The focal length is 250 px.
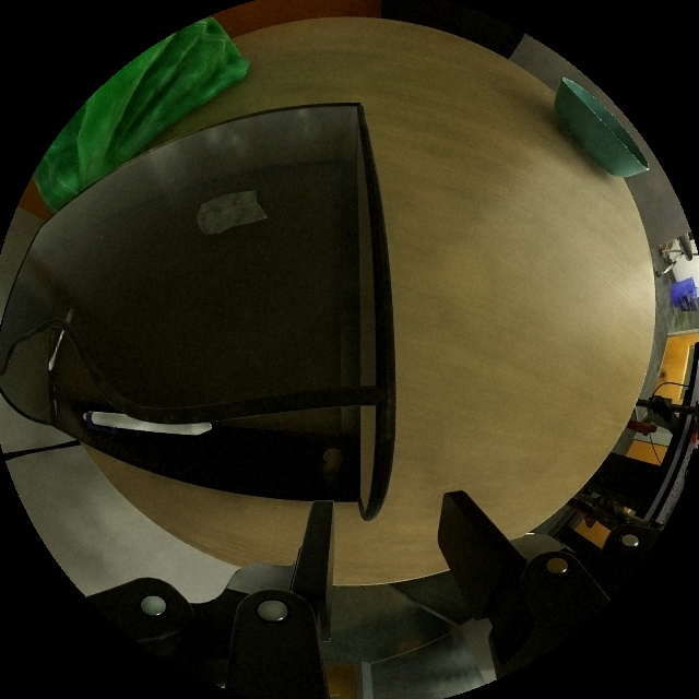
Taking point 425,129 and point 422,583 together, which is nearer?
point 425,129

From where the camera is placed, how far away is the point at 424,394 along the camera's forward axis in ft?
0.422

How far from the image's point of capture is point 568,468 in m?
0.125

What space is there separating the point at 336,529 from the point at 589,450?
0.207 m

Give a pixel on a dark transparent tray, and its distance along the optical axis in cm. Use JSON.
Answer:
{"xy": [157, 293], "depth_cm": 5.6}

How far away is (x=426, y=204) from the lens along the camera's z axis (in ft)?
0.447

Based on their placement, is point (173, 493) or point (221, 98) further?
point (221, 98)

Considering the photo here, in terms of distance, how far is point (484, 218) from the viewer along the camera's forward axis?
0.136 metres

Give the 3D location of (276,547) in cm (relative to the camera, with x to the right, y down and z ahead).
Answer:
(-4.7, 12.8, 12.1)

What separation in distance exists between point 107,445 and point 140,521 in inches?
11.99

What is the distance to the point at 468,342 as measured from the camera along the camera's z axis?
0.131 metres

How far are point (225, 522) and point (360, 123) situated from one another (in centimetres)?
23.3

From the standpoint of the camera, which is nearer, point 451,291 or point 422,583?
point 451,291

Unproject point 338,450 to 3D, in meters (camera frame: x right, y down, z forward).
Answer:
(-0.006, 0.054, 0.126)

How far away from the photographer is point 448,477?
12.5cm

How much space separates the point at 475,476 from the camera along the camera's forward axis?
0.411 ft

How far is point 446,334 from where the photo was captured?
13.1 centimetres

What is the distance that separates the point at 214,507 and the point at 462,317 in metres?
0.194
